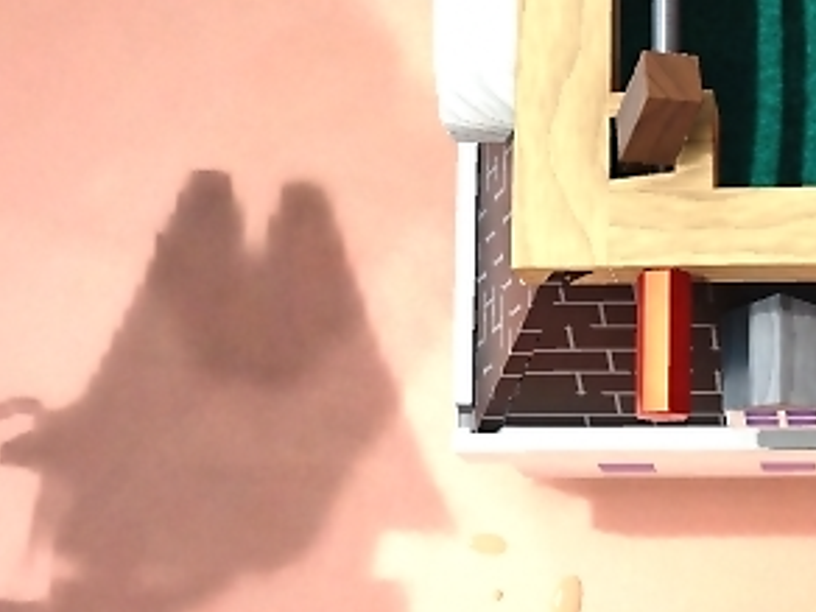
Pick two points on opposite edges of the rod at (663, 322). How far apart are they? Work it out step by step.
Actual span: about 2.7 cm
Edges: (663, 268), (663, 421)
Apparent span = 421 - 268 = 153 px
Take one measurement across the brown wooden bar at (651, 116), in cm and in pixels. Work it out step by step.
Actual span: about 1.3 cm
Edges: (620, 104), (688, 131)
Apparent span = sqrt((688 - 620)^2 + (131 - 104)^2) = 73 px
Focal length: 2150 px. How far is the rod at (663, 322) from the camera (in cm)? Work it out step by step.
Distance from the camera = focal length * actual span / apparent span = 2150 * 2.7 / 153 = 37.9 cm
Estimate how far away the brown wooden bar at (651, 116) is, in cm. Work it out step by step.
Distance from the camera = focal length * actual span / apparent span = 2150 * 1.3 / 73 = 38.3 cm
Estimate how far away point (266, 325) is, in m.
0.535
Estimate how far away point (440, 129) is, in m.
0.540
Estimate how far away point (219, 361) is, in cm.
53.4
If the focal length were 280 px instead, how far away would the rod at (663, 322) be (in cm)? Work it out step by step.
Distance from the camera = focal length * actual span / apparent span = 280 * 2.7 / 153 = 4.9 cm
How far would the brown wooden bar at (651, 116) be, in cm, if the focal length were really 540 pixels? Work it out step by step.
Distance from the camera = focal length * actual span / apparent span = 540 * 1.3 / 73 = 9.6 cm
